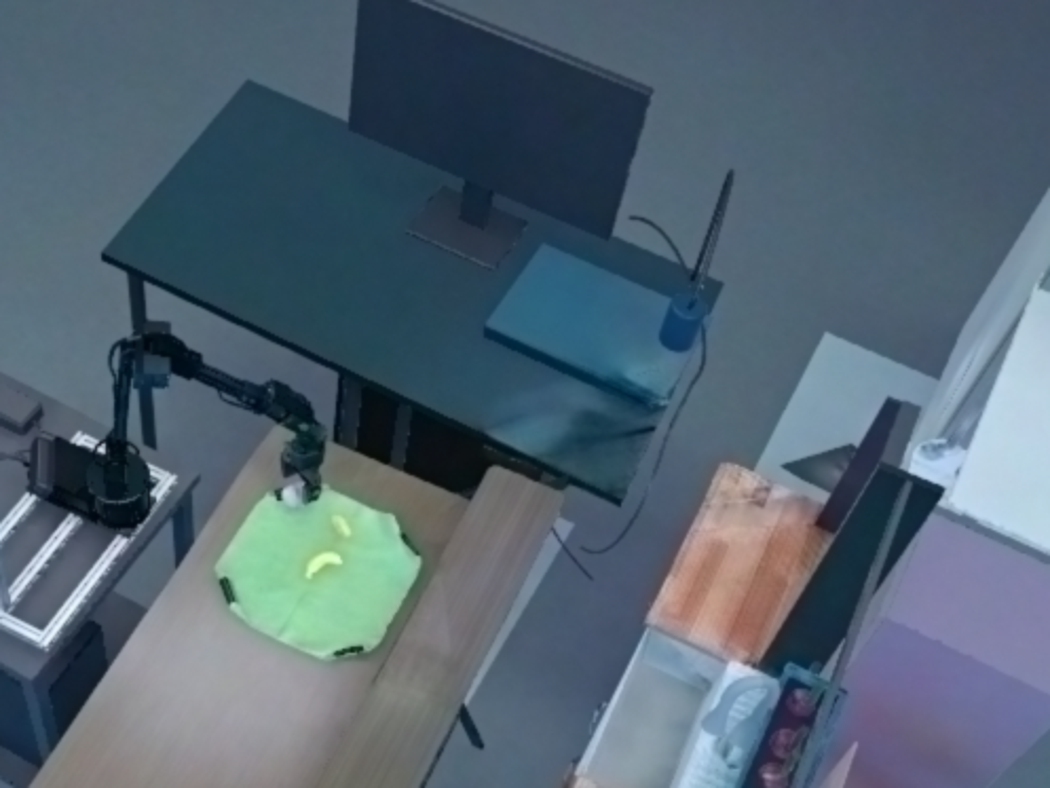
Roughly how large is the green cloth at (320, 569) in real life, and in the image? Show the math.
Physical span ≈ 28.7 cm
Edges: (239, 529), (396, 608)
Apparent span = √((396 − 239)² + (608 − 529)²) = 176 px
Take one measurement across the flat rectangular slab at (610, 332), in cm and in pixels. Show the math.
Physical span ≈ 36.1 cm
Edges: (511, 287), (686, 367)
Apparent span = √((686 − 511)² + (367 − 287)²) = 192 px
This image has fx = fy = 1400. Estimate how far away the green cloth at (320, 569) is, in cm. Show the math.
Depth = focal length × physical span / apparent span = 1400 × 28.7 / 176 = 228.3 cm
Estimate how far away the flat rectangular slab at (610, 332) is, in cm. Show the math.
Depth = focal length × physical span / apparent span = 1400 × 36.1 / 192 = 263.2 cm
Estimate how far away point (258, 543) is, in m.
2.24
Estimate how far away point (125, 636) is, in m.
2.79
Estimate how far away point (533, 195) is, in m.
2.62
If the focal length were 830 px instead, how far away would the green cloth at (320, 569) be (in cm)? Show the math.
Depth = focal length × physical span / apparent span = 830 × 28.7 / 176 = 135.3 cm
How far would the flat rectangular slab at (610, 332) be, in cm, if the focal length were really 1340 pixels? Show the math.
Depth = focal length × physical span / apparent span = 1340 × 36.1 / 192 = 251.9 cm
